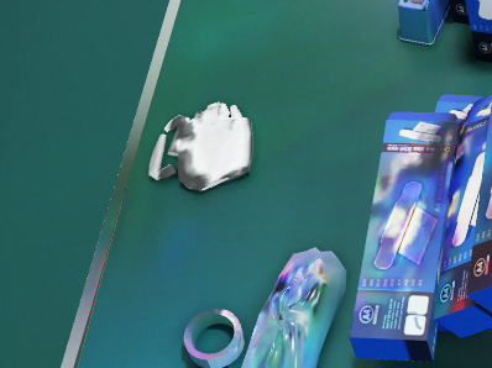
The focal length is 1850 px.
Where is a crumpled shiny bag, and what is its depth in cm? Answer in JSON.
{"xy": [301, 330], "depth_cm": 306.8}
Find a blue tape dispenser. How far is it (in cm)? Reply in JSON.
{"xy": [428, 14], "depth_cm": 340.9}
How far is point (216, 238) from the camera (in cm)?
326.7
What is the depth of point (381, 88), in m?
3.417
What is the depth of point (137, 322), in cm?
318.5
